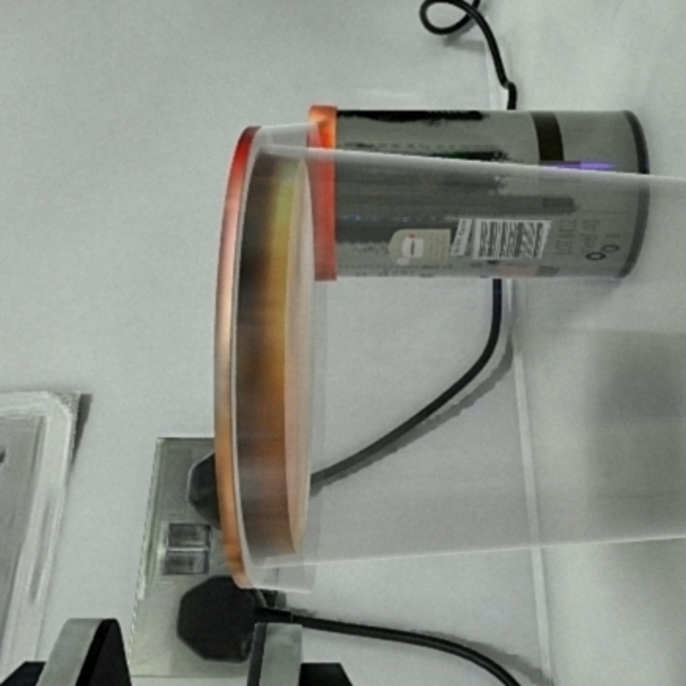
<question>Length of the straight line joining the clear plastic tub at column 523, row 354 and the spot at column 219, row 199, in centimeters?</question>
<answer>52.2 centimeters.</answer>
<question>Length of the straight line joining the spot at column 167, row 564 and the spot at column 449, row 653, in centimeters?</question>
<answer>17.9 centimeters.</answer>
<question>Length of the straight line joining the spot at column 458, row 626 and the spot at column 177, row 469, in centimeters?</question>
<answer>20.4 centimeters.</answer>
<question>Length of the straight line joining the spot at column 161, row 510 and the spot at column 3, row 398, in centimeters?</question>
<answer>13.9 centimeters.</answer>
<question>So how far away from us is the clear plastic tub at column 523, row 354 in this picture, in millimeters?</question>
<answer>139 millimeters.</answer>
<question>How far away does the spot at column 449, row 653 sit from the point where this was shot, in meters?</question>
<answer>0.470 meters.</answer>
